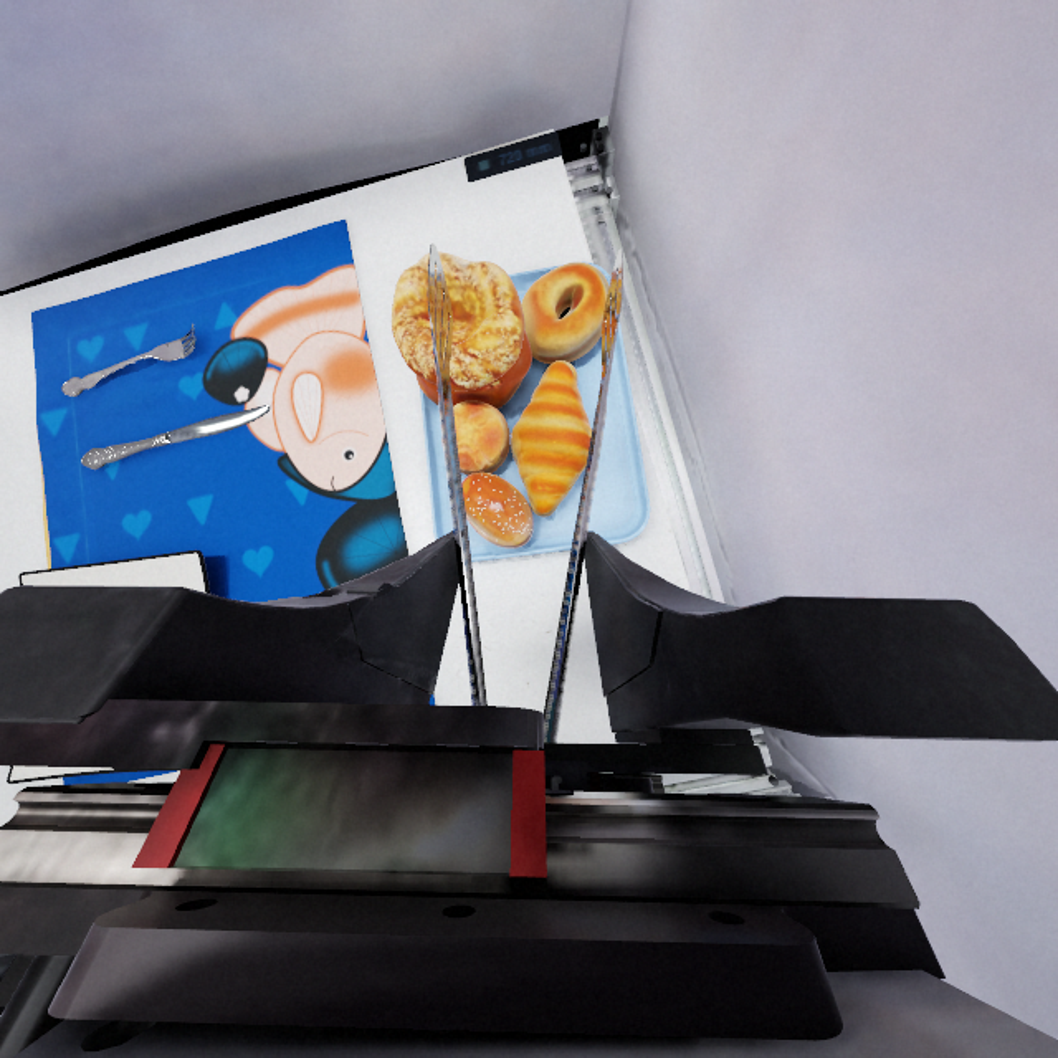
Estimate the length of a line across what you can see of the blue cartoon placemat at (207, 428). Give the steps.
Real span ≈ 42.2 cm
Edges: (40, 460), (379, 397)
Span in pixels = √((379 - 40)² + (460 - 397)²) = 345 px
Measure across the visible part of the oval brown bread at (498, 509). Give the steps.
Real span ≈ 6.9 cm
Edges: (498, 476), (498, 547)
Span in pixels = 547 - 476 = 71 px
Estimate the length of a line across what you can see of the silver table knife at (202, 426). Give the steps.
Real span ≈ 23.5 cm
Edges: (82, 462), (270, 407)
Span in pixels = √((270 - 82)² + (462 - 407)²) = 196 px
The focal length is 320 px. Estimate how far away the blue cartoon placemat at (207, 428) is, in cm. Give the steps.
Distance from the camera = focal length · real span / span in pixels = 320 · 42.2 / 345 = 39.1 cm
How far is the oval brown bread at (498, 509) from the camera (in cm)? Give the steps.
Distance from the camera = focal length · real span / span in pixels = 320 · 6.9 / 71 = 31.1 cm
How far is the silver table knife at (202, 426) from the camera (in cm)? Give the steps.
Distance from the camera = focal length · real span / span in pixels = 320 · 23.5 / 196 = 38.4 cm
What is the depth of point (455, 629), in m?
0.334
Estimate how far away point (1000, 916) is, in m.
0.185
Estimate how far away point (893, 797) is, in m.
0.233
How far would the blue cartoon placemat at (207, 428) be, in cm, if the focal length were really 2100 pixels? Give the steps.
Distance from the camera = focal length · real span / span in pixels = 2100 · 42.2 / 345 = 256.9 cm
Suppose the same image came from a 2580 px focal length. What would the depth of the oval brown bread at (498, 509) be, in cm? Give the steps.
Distance from the camera = focal length · real span / span in pixels = 2580 · 6.9 / 71 = 250.7 cm
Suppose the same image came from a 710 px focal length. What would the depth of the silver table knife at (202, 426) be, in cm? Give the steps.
Distance from the camera = focal length · real span / span in pixels = 710 · 23.5 / 196 = 85.1 cm
